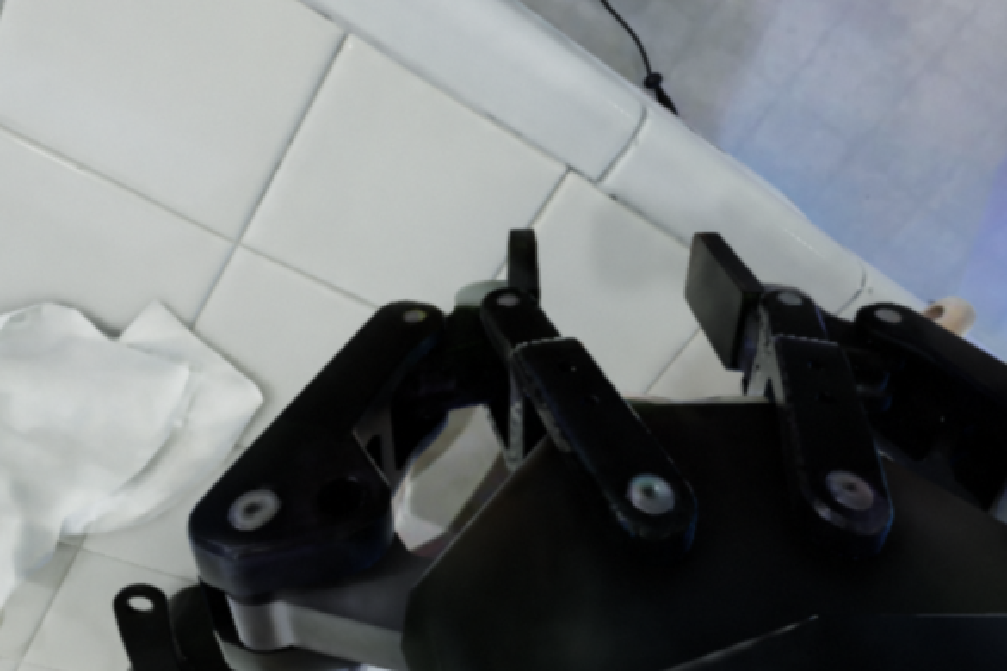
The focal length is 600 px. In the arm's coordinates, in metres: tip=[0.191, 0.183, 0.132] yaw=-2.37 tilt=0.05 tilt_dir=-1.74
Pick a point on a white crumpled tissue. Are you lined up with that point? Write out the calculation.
White crumpled tissue: pixel (14, 412)
Going straight down, the gripper lands at: (559, 156)
Gap right in the picture ≈ -0.261 m
Gap up in the picture ≈ -0.125 m
Picture right, in the arm's axes = (cos(yaw), sin(yaw)) = (cos(-2.37), sin(-2.37)) = (-0.717, -0.697)
Picture up, in the arm's axes = (-sin(yaw), cos(yaw)) = (0.697, -0.717)
Move = gap right × picture right + gap up × picture up = -0.261 × (-0.717, -0.697) + (-0.125) × (0.697, -0.717) = (0.100, 0.272) m
Target = tip + move = (0.191, 0.183) + (0.100, 0.272) = (0.291, 0.455) m
Length of the move = √(0.100² + 0.272²) = 0.290 m
Lined up (within 0.02 m)? 0.290 ≥ 0.02, so no
